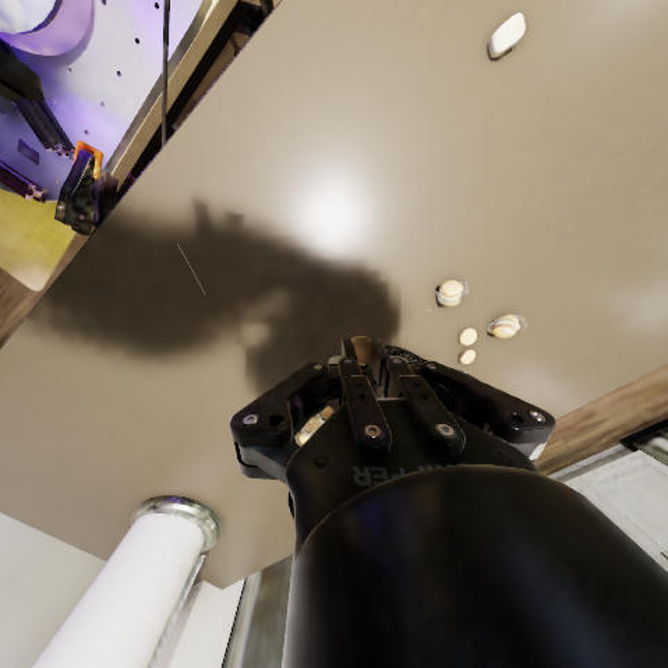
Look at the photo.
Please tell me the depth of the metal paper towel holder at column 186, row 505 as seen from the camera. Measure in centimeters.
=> That's 38.8 centimeters.
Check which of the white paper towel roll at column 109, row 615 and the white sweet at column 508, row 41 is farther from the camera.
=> Probably the white paper towel roll.
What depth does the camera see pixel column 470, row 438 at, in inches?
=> About 3.0 inches.
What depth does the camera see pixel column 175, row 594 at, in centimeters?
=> 31.9 centimeters from the camera.
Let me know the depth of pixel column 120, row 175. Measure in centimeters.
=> Maybe 30.7 centimeters.
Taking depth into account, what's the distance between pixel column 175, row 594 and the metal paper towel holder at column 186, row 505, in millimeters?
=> 118 millimeters
